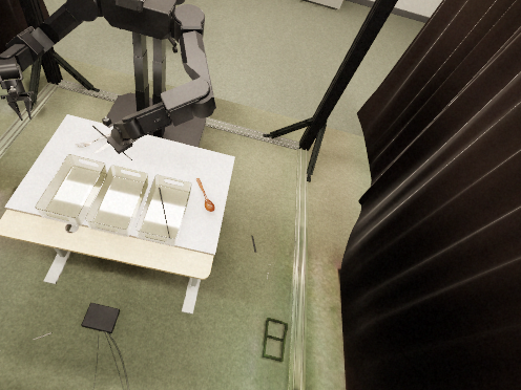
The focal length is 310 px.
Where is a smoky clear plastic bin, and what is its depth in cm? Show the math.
Pixel: (173, 197)
Edges: (154, 242), (172, 178)
Size in pixels = sqrt((172 - 154)^2 + (242 - 178)^2) = 66 px
Actual size: about 27.0 cm
Depth = focal length * actual size / size in pixels = 310 * 27.0 / 66 = 126.8 cm
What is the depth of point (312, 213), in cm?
218.3
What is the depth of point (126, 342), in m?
1.534
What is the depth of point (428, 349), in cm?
114.9
